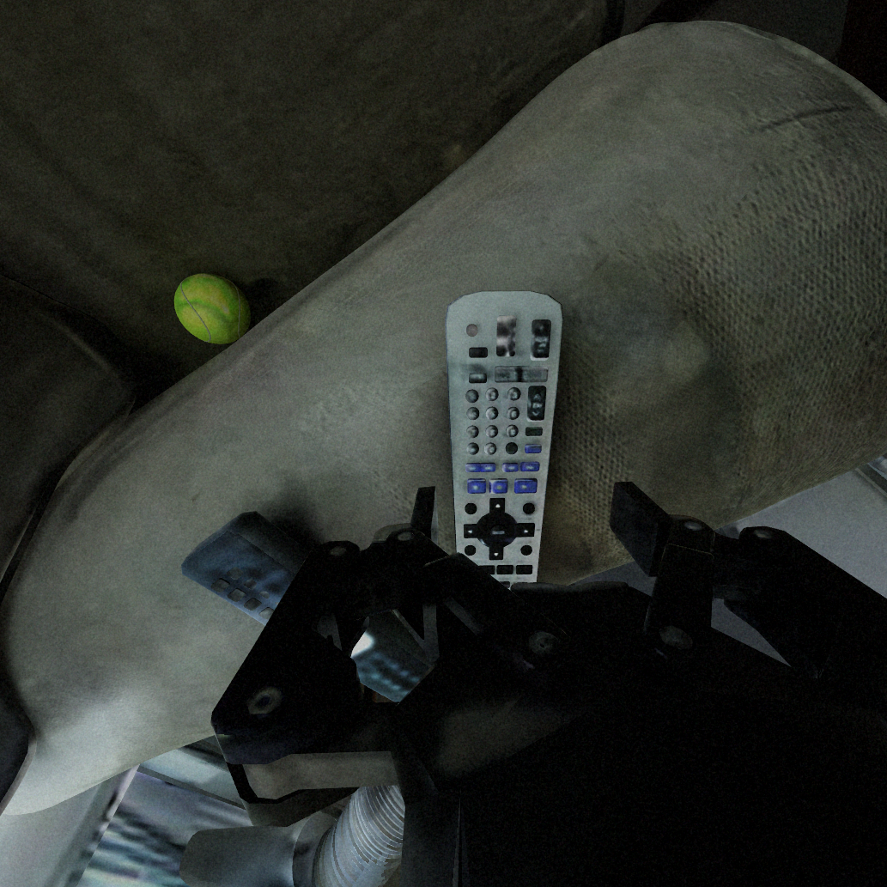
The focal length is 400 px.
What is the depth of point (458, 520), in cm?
21.3
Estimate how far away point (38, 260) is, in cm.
37.7
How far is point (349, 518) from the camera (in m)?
0.235
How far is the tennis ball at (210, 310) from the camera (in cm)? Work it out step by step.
Actual size ≈ 6.2 cm
Opposite edges: (197, 338), (227, 279)
Size in pixels = √((227 − 197)² + (338 − 279)²) = 66 px
Depth = focal length × actual size / size in pixels = 400 × 6.2 / 66 = 37.6 cm
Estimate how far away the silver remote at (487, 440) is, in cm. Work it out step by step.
Actual size ≈ 4.9 cm
Opposite edges: (449, 440), (552, 440)
Size in pixels = 552 − 449 = 103 px
Depth = focal length × actual size / size in pixels = 400 × 4.9 / 103 = 19.0 cm
